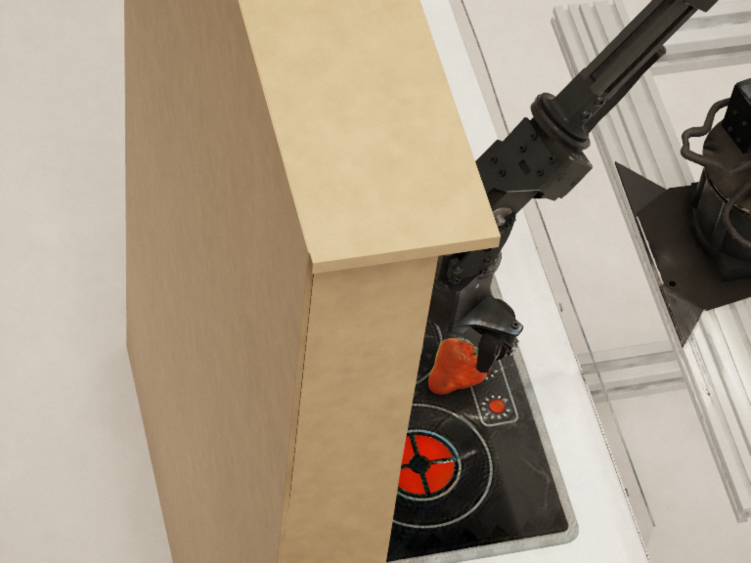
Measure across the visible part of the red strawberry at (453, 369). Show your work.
Real span ≈ 3.9 cm
Edge pixels: (444, 340), (460, 388)
Apparent span = sqrt((460 - 444)^2 + (388 - 340)^2) = 51 px
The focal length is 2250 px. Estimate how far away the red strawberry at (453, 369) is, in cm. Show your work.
Depth = focal length * real span / apparent span = 2250 * 3.9 / 51 = 172.1 cm
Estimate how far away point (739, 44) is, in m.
1.924
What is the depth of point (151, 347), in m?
2.118
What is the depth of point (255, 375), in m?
1.505
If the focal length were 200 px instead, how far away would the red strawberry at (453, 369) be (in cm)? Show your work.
Depth = focal length * real span / apparent span = 200 * 3.9 / 51 = 15.3 cm
